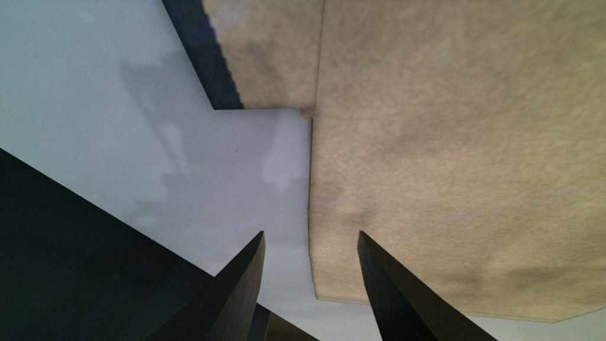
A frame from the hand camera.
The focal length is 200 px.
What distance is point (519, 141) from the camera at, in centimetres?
approximately 9 cm

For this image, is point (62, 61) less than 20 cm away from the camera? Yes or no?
yes

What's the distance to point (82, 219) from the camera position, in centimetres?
approximately 22 cm

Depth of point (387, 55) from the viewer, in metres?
approximately 0.07 m

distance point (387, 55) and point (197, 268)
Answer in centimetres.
approximately 38 cm

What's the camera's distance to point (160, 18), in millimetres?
approximately 78 mm

